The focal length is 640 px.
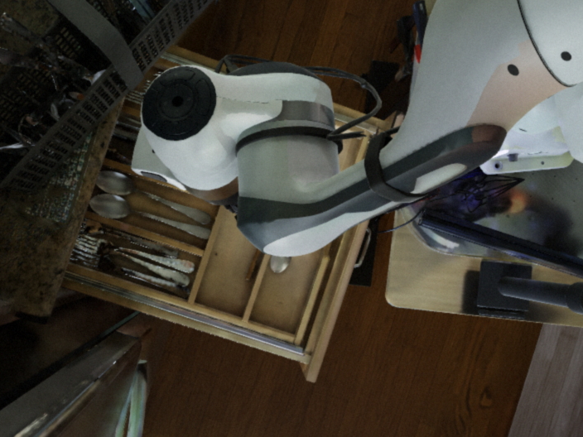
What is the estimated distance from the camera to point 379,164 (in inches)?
19.30

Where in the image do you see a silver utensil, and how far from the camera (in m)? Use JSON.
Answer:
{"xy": [8, 57], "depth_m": 0.813}

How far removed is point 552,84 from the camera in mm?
429

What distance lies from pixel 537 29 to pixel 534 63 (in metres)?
0.023

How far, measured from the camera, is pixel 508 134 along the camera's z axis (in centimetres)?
95.8

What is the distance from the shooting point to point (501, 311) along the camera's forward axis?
1117 millimetres

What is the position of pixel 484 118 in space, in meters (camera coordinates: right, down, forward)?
(0.136, -0.070, 0.446)

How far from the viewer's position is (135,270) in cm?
108.8

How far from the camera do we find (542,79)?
425 millimetres

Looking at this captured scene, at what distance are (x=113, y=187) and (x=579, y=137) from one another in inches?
28.70

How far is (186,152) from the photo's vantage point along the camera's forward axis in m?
0.558

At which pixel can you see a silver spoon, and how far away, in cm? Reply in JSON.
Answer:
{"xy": [117, 204], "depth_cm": 108.6}

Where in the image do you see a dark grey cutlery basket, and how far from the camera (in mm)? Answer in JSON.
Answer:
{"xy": [70, 16], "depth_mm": 764}

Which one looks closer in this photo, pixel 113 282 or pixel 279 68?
pixel 279 68

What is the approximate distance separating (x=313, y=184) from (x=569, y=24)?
0.237 metres

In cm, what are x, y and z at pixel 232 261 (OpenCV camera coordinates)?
(-10.3, 7.6, 110.4)

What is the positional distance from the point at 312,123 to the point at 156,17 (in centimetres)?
38.7

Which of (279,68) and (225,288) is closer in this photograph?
(279,68)

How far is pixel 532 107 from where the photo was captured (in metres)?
0.459

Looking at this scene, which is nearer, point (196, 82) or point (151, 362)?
point (196, 82)
